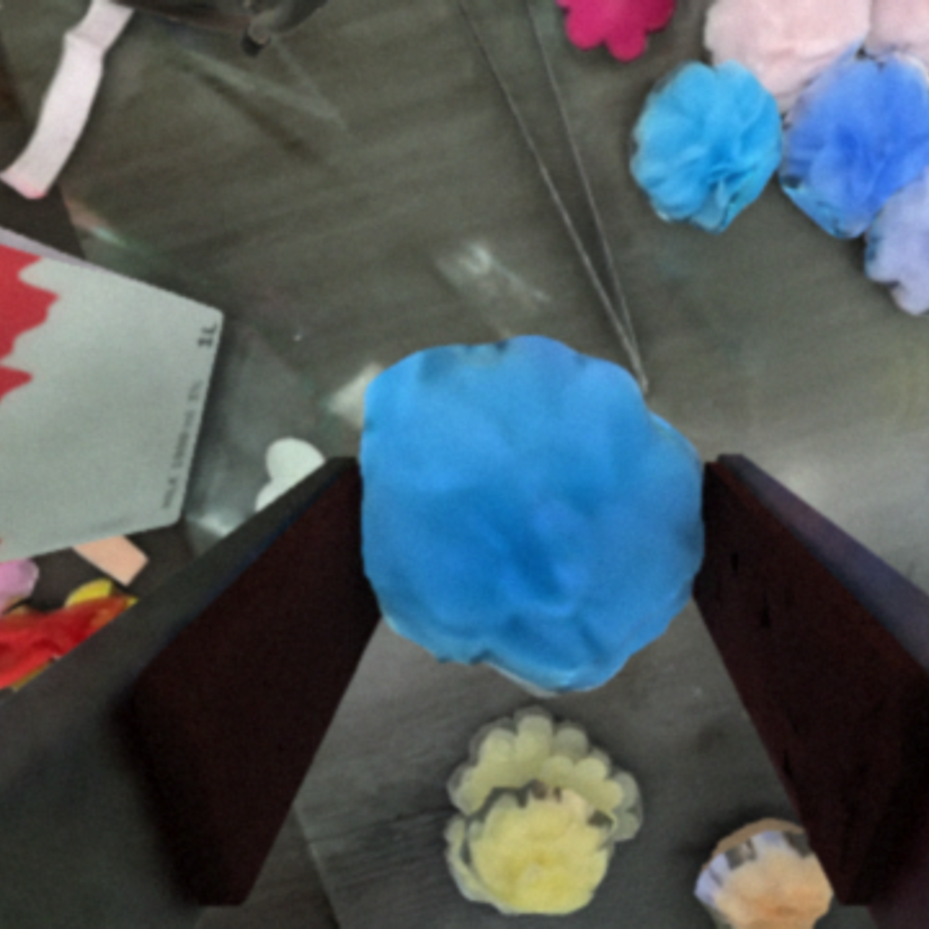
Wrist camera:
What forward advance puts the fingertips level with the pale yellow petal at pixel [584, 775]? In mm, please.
roughly 77 millimetres

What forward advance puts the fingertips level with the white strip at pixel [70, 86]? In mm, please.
roughly 136 millimetres

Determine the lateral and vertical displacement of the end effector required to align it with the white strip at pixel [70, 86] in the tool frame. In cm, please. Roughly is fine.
left by 15 centimetres, up by 9 centimetres

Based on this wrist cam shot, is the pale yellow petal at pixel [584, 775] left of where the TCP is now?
no

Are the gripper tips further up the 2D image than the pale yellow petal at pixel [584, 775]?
yes

